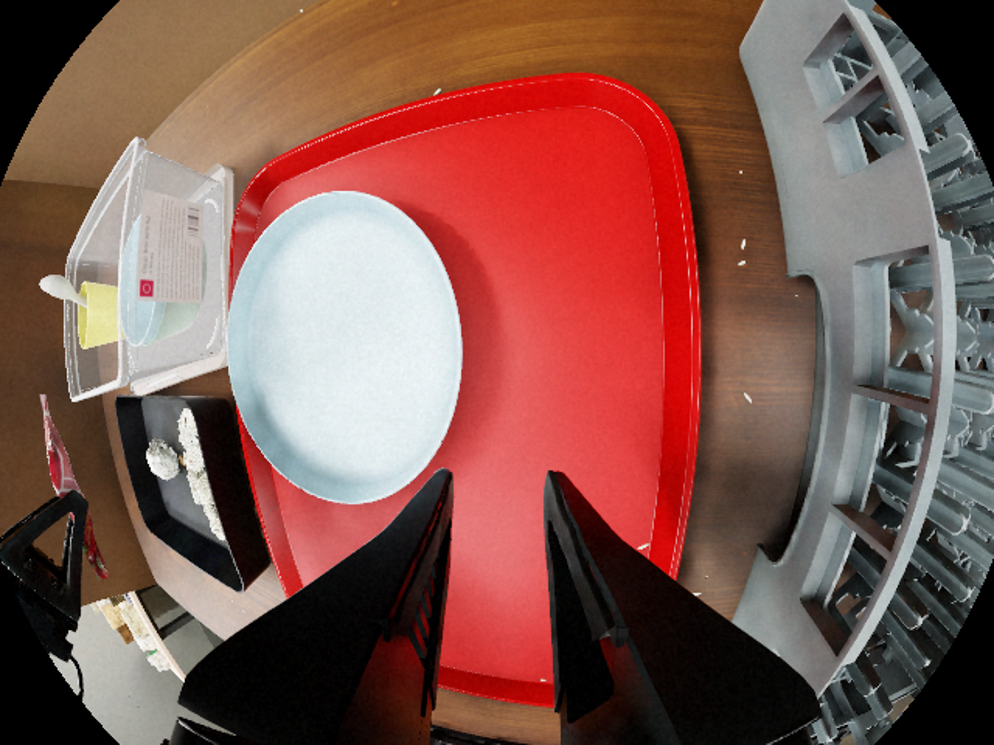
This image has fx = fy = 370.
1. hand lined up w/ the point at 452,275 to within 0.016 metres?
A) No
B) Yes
A) No
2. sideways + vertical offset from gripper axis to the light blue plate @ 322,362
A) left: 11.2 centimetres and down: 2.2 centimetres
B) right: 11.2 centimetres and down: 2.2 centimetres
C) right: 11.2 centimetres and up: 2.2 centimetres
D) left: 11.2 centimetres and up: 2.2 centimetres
A) left: 11.2 centimetres and down: 2.2 centimetres
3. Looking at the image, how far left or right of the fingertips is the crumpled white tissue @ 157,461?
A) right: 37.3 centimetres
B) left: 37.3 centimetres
B) left: 37.3 centimetres
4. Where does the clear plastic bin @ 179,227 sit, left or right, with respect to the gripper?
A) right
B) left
B) left
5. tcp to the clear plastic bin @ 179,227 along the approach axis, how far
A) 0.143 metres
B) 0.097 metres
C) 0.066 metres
A) 0.143 metres
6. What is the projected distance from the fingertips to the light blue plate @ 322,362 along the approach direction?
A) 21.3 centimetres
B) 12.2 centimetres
B) 12.2 centimetres
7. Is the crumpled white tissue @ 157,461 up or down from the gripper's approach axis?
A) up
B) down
B) down
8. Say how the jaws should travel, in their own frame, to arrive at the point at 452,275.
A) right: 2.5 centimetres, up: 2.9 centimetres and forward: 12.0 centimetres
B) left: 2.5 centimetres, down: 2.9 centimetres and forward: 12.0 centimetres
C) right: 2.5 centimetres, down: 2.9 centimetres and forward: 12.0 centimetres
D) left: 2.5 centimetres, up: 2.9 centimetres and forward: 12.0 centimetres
D) left: 2.5 centimetres, up: 2.9 centimetres and forward: 12.0 centimetres
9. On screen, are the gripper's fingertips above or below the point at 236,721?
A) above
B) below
A) above
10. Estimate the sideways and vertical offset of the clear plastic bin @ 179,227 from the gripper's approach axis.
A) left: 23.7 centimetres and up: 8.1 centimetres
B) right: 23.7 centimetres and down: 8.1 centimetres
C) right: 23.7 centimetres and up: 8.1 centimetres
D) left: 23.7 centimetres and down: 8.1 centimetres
A) left: 23.7 centimetres and up: 8.1 centimetres
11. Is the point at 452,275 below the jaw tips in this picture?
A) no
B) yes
A) no
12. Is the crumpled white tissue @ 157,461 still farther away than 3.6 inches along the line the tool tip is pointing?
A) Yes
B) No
A) Yes
